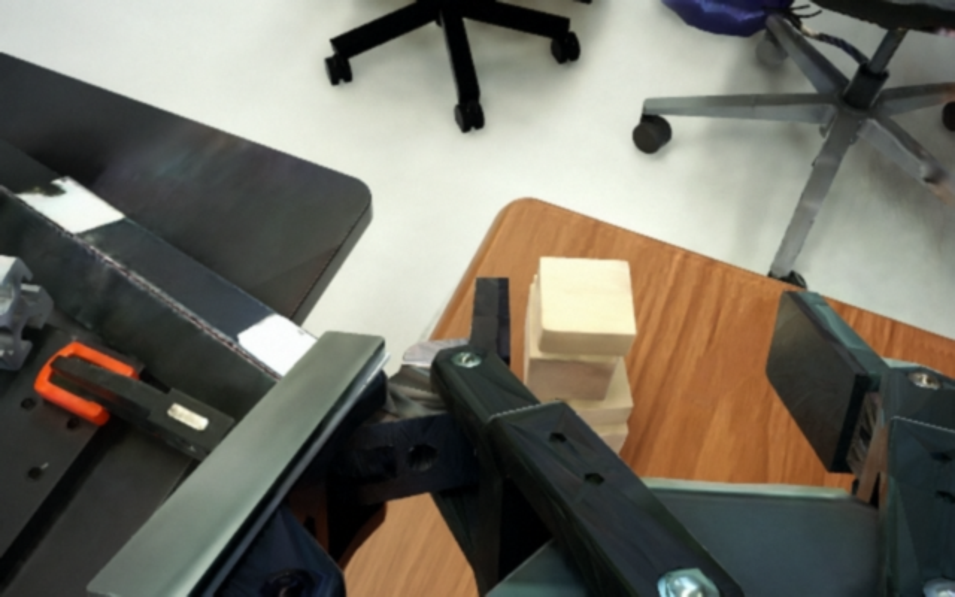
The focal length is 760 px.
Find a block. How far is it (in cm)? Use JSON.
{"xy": [567, 297], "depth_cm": 24.3}
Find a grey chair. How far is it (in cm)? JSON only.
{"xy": [839, 96], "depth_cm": 130.1}
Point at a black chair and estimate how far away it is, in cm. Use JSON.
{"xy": [458, 41], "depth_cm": 147.3}
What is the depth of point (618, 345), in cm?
24.2
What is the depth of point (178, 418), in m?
0.309
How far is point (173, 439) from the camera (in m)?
0.318
